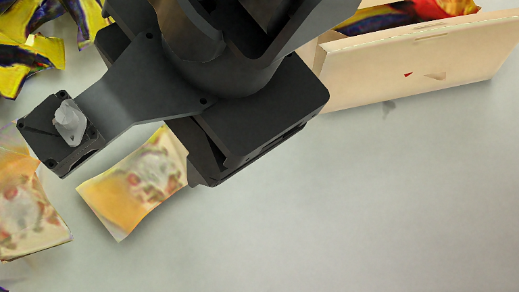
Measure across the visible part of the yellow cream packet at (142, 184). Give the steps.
Actual size ≈ 3.5 cm
Opposite edges: (122, 159), (159, 204)
Size in the image = √((159 − 122)² + (204 − 159)²) = 58 px
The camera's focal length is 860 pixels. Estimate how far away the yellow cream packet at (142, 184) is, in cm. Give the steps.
Depth = focal length × actual size ÷ size in the image = 860 × 3.5 ÷ 58 = 51.9 cm
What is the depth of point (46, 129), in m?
0.349
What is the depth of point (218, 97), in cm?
39.5
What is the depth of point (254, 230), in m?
0.514
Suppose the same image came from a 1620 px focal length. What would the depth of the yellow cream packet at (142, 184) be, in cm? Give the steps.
Depth = focal length × actual size ÷ size in the image = 1620 × 3.5 ÷ 58 = 97.8 cm
